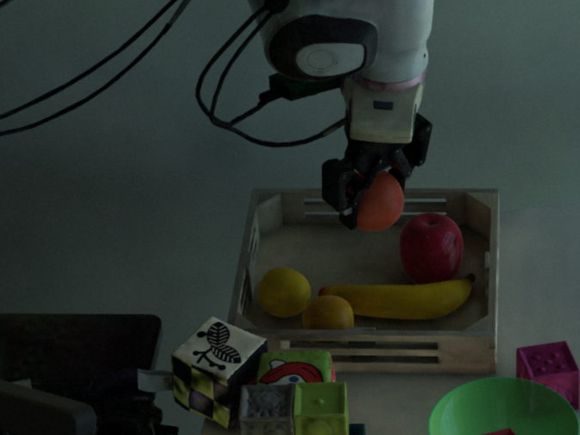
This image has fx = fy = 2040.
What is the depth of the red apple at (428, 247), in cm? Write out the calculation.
True span: about 7.5 cm
Edge pixels: (399, 252), (463, 243)
Apparent span = sqrt((463 - 399)^2 + (252 - 243)^2) = 65 px
Depth = focal length * true span / apparent span = 2040 * 7.5 / 65 = 235.4 cm
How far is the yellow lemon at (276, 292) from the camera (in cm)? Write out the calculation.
True span: about 6.1 cm
Edge pixels: (258, 292), (310, 292)
Apparent span = 310 - 258 = 52 px
Depth = focal length * true span / apparent span = 2040 * 6.1 / 52 = 239.3 cm
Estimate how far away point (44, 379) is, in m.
2.406
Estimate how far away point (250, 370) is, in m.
2.221
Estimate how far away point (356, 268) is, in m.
2.442
